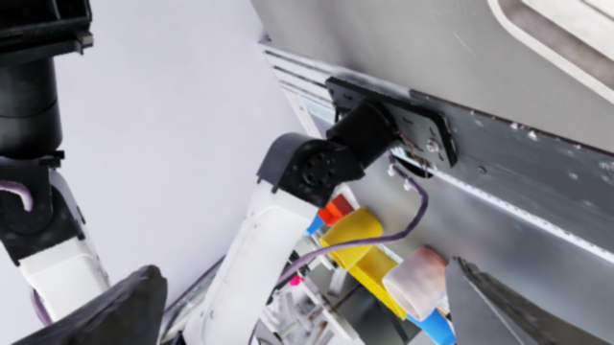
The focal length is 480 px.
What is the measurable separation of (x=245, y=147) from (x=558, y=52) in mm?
617

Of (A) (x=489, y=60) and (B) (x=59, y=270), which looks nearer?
(A) (x=489, y=60)

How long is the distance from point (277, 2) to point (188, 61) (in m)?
0.20

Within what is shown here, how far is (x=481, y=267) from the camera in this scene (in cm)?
66.2

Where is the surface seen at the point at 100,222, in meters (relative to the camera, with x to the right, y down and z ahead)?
(-0.328, 0.080, 0.764)

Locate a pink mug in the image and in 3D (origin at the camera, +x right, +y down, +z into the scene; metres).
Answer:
[414,290], at (0.166, 0.182, 0.739)

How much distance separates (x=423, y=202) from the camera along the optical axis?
1.796ft

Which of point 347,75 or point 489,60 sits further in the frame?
point 347,75

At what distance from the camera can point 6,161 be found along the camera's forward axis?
1.334 ft

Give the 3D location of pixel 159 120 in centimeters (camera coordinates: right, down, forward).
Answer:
(-23.1, -8.2, 75.4)

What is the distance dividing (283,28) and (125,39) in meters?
0.23

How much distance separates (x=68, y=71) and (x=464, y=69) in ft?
1.74

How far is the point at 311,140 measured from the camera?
493 millimetres

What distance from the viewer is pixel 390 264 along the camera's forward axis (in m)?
1.01

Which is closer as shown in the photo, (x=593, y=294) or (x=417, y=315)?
(x=593, y=294)

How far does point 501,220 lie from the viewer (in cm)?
52.5

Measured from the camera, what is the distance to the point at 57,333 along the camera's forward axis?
93mm

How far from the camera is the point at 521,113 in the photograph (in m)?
0.38
